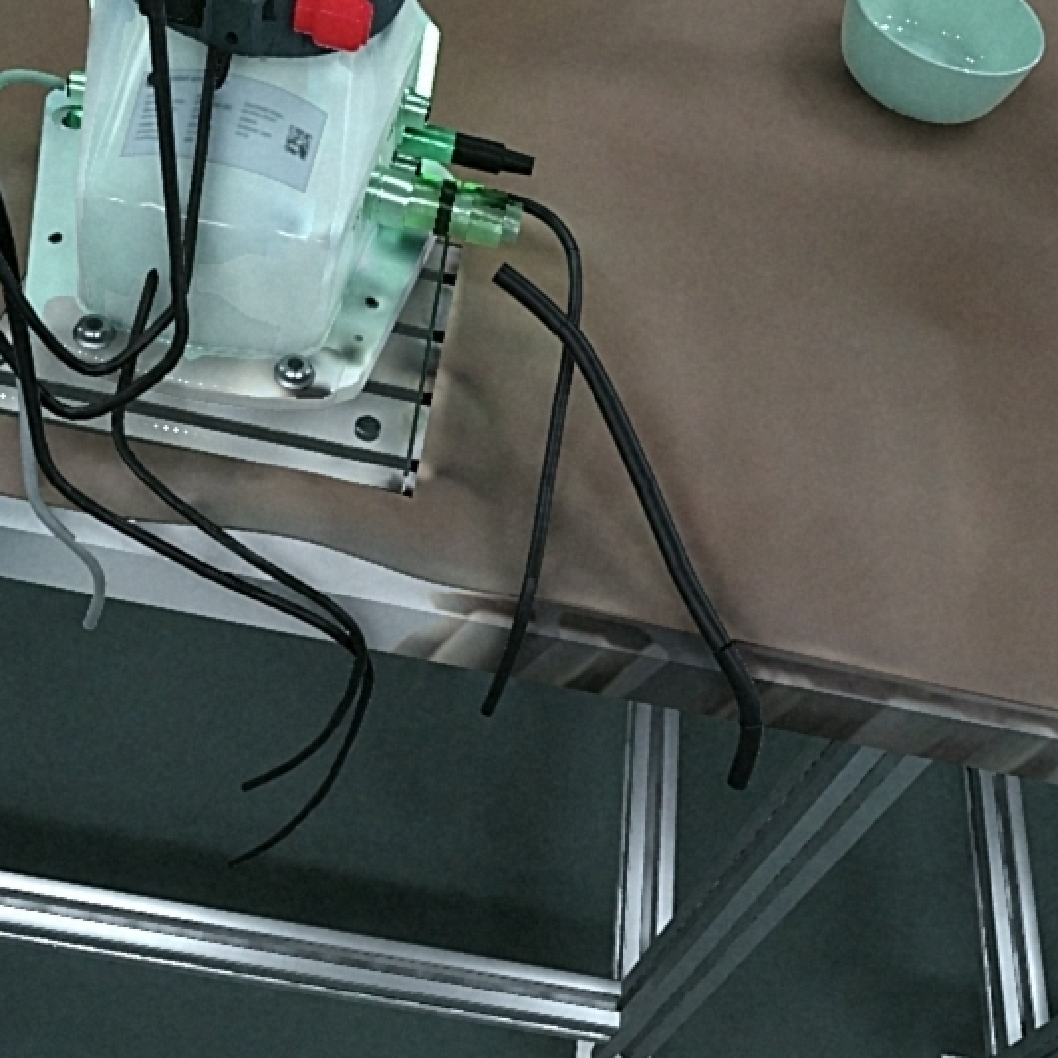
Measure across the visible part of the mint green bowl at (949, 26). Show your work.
True size ~ 11.1 cm
Edges: (843, 7), (1029, 69)
Apparent size = sqrt((1029 - 843)**2 + (69 - 7)**2) = 196 px
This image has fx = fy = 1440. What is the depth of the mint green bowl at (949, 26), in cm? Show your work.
Depth = focal length * true size / apparent size = 1440 * 11.1 / 196 = 81.6 cm
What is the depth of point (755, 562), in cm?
63.4
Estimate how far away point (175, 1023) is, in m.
1.199
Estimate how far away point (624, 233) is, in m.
0.739
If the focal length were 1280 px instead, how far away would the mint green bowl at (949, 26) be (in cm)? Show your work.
Depth = focal length * true size / apparent size = 1280 * 11.1 / 196 = 72.5 cm
